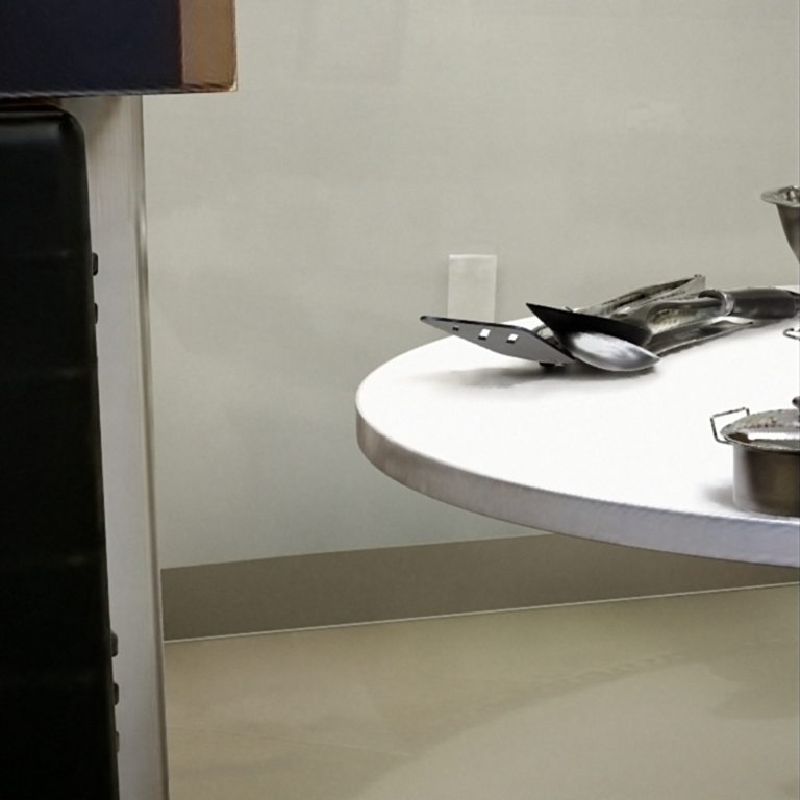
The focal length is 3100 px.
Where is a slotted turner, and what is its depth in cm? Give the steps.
Location: (547, 354)
Edges: (421, 316), (575, 358)
Apparent size = √((575 − 421)² + (358 − 316)²) = 160 px
Real size ≈ 11.0 cm
Distance = focal length × real size / apparent size = 3100 × 11.0 / 160 = 213.1 cm
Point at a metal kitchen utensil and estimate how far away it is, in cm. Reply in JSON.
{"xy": [577, 340], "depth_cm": 204.1}
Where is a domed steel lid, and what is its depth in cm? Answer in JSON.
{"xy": [775, 423], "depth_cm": 164.9}
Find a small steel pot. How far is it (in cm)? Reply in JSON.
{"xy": [759, 480], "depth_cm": 163.9}
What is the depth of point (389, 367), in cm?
212.6
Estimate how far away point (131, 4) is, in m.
2.023
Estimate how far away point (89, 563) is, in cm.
207.4
